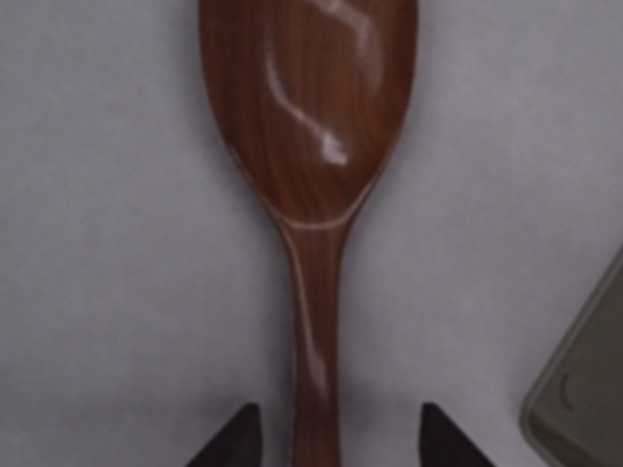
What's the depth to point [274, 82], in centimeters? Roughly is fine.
10 cm
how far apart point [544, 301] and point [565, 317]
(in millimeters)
9 mm
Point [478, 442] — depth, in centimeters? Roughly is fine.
12 cm
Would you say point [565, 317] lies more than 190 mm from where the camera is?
No
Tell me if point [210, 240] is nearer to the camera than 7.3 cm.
No
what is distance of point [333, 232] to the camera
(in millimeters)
97 mm
